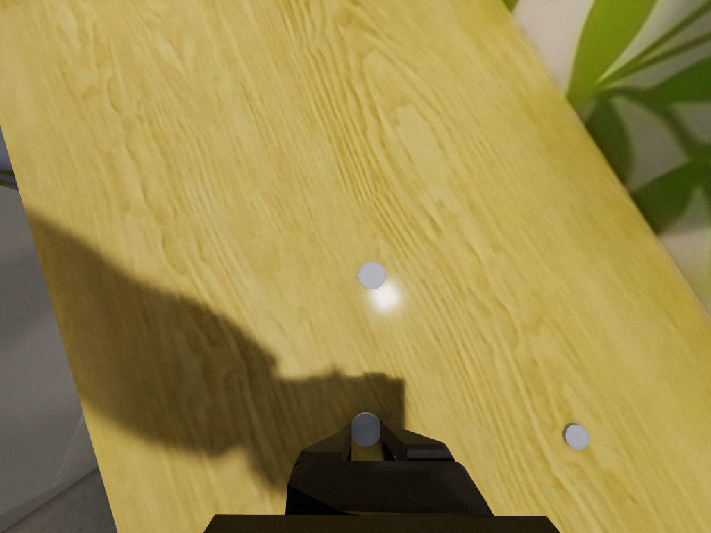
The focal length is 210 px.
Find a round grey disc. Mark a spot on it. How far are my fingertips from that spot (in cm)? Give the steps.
Where the fingertips would meet: pixel (365, 429), depth ≈ 15.7 cm
Round grey disc: pixel (364, 425), depth ≈ 15.5 cm
Ahead = object depth - fingertip depth = 15.5 - 15.7 = -0.2 cm
Right of the fingertips ≈ -0.1 cm
Down from the fingertips ≈ -0.6 cm
Total distance = sqrt(ahead^2 + right^2 + down^2) = sqrt((-0.2)^2 + (-0.1)^2 + (-0.6)^2) = 0.6 cm
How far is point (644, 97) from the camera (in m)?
0.17
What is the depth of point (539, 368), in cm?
18.7
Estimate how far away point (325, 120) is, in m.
0.22
